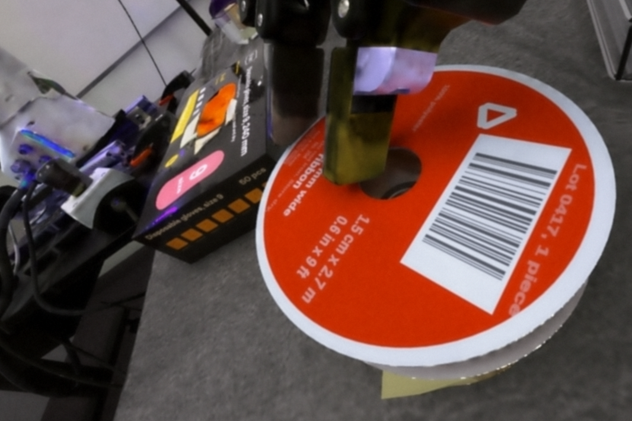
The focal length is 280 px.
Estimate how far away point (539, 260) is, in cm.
5.6
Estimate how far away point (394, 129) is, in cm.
9.7
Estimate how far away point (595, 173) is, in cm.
6.1
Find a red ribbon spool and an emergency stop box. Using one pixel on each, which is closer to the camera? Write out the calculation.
Red ribbon spool: at (520, 252), depth ≈ 5.9 cm
Emergency stop box: at (100, 192), depth ≈ 37.5 cm
Compare the depths: 5.9 < 37.5
Answer: red ribbon spool
